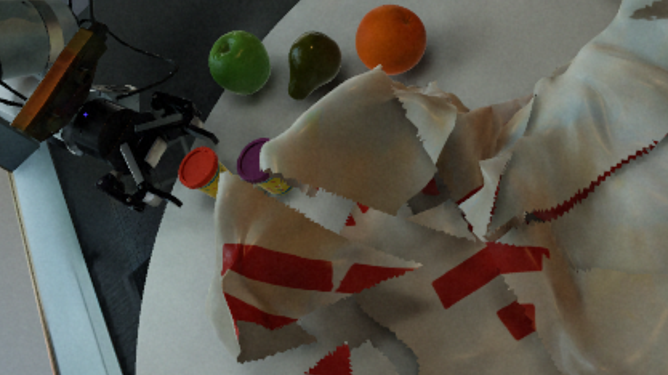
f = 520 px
A grasp on the green toy fruit @ [229, 58] requires a jaw opening of about 0.078 meters.
In this photo, of the green toy fruit @ [229, 58] and the white bag @ [633, 281], the one closer to the camera is the white bag.
